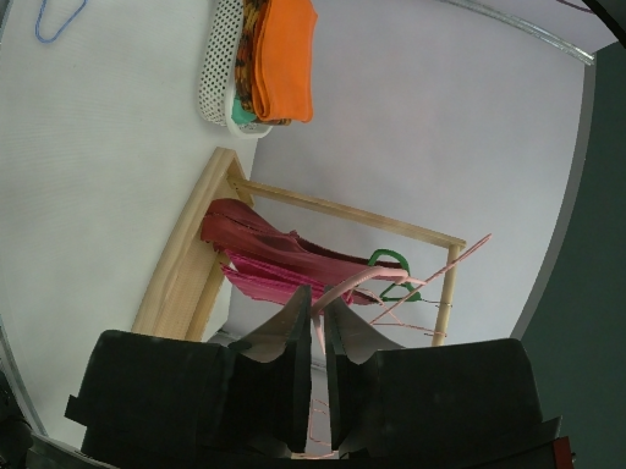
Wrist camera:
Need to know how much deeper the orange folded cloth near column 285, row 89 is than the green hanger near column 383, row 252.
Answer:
8.6 cm.
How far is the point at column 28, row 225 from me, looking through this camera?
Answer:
23.5 cm.
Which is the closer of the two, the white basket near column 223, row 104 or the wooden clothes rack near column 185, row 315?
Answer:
The white basket.
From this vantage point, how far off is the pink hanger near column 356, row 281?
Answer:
10.0 cm.
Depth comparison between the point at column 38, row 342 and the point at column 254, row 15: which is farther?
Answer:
The point at column 254, row 15.
